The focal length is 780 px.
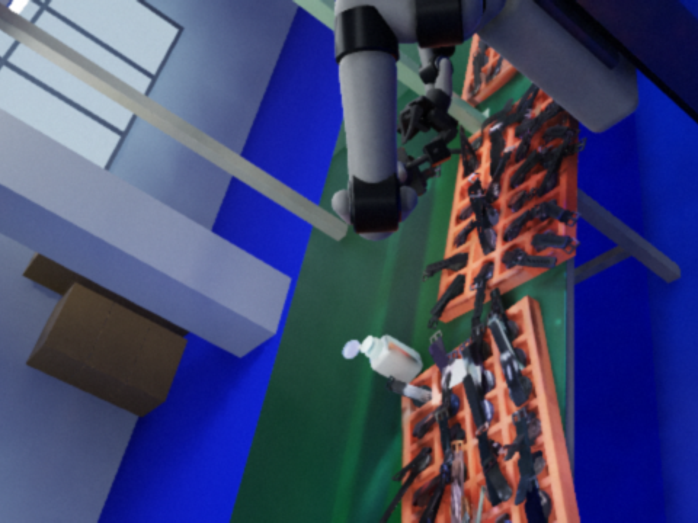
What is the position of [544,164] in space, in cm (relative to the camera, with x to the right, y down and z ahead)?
(37.6, -18.6, 149.3)

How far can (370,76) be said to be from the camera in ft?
3.381

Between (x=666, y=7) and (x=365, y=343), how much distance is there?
2.606ft

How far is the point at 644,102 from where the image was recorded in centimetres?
263.9

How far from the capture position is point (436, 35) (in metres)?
1.037

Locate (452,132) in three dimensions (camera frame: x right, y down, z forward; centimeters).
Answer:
(21.4, -26.4, 160.1)

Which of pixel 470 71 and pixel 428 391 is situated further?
pixel 470 71

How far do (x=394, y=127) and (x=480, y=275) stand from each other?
47.7 cm

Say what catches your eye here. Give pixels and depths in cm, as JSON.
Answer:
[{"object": "black wristwatch", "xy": [455, 262], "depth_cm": 156.4}, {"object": "orange tray", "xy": [490, 423], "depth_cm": 125.3}, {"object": "white bottle", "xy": [397, 358], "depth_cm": 150.6}]

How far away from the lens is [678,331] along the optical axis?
79.31 inches

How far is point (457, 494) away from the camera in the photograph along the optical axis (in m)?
1.195

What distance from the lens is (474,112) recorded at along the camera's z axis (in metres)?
1.824

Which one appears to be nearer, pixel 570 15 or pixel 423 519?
pixel 570 15

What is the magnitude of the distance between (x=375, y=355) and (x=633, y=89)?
66.6cm

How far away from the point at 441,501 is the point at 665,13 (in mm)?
806

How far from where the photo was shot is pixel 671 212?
2.261 metres

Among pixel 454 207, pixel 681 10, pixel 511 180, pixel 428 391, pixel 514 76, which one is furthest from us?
pixel 514 76

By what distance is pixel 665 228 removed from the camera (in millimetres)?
2248
